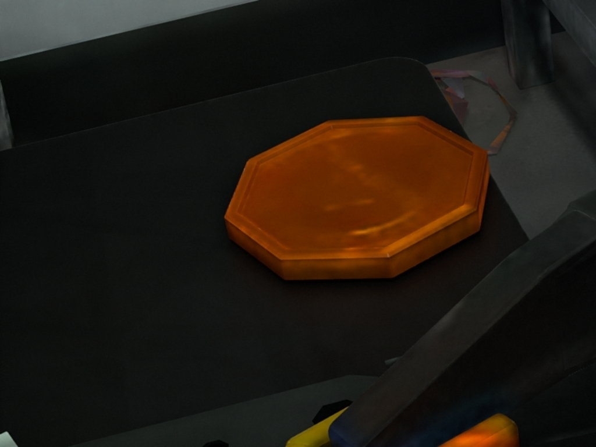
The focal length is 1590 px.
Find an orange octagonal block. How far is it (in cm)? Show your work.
Location: (327, 181)
Opposite edges: (229, 205), (485, 193)
Size in the image = √((485 - 229)² + (205 - 193)²) = 256 px
Physical size ≈ 6.4 cm
Depth = focal length · physical size / size in the image = 1590 · 6.4 / 256 = 39.8 cm
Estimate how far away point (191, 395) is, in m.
0.347
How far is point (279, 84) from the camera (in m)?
0.463
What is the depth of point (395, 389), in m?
0.281
